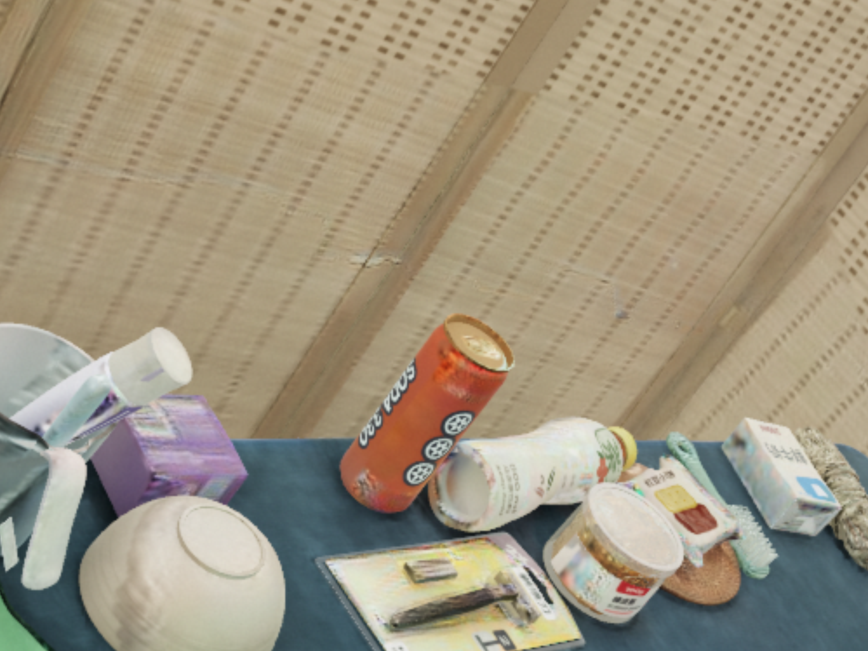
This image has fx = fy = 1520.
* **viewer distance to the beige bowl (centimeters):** 82.3
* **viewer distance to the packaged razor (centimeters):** 99.5
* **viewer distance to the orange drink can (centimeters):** 99.1
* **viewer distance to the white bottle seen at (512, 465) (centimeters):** 108.2
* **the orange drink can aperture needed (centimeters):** 5.7
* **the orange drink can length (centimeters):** 15.0
